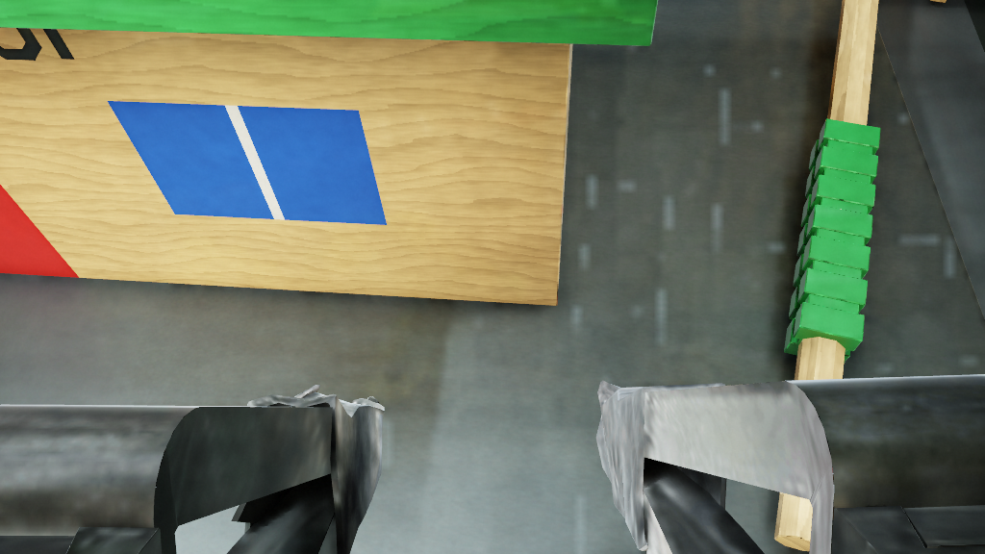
pre-approach end effector alignment for the rake at pixel (831, 260)	right by 3.7 inches; up by 0.5 inches
range to the point at (889, 364) from gripper tips	5.5 inches
the point at (222, 237) left or right of hand	left
the point at (87, 272) left/right of gripper	left
the rake at pixel (831, 260) camera distance	8.6 inches
